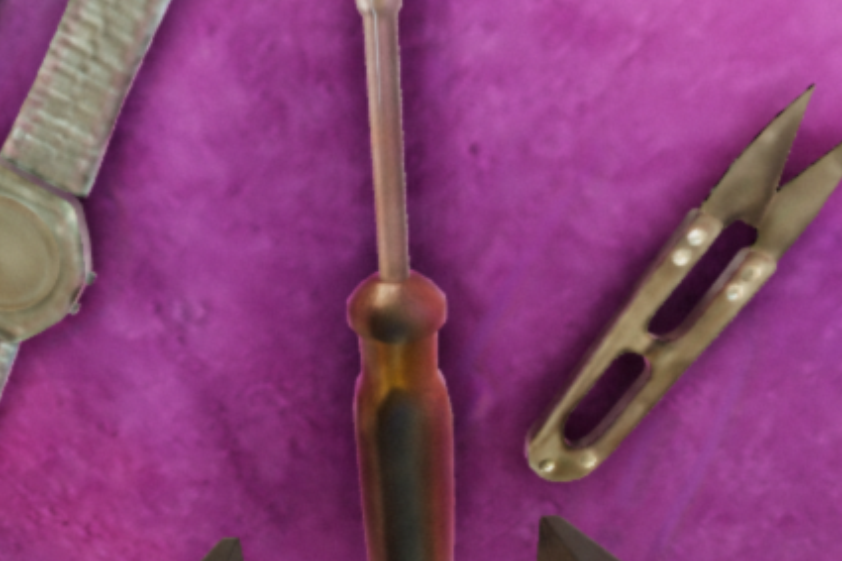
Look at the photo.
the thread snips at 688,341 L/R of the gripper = right
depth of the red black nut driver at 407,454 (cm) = 13.5
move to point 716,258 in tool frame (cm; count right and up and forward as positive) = 7.2, 3.4, 5.2
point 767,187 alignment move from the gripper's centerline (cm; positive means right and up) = 7.6, 5.0
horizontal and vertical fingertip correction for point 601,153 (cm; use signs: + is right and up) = 4.5, 5.6
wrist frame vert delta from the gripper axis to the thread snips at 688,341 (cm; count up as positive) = 1.7
